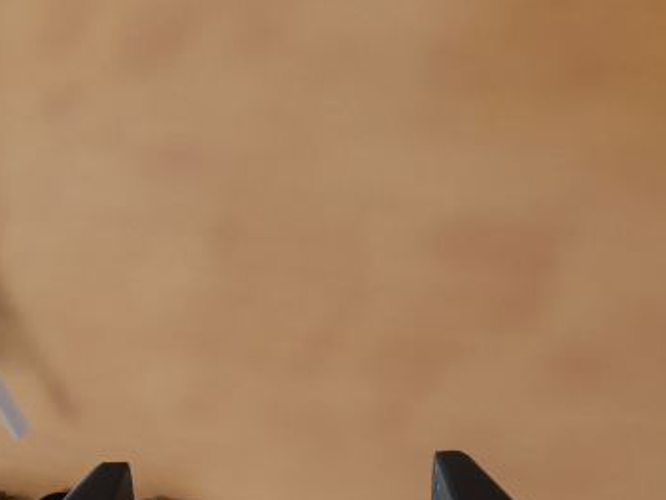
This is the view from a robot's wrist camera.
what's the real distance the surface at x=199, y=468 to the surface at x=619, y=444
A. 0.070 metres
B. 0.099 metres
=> A
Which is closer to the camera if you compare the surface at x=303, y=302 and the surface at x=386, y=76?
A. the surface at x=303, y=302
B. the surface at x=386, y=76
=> B
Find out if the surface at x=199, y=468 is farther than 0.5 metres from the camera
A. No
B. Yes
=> A
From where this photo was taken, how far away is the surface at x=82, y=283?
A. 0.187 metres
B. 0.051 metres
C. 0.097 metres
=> A
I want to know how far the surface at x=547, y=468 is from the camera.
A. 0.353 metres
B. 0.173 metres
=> B
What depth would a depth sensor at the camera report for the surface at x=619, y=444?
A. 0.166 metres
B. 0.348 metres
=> A
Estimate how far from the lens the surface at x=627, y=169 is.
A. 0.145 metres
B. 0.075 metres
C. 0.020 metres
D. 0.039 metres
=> A
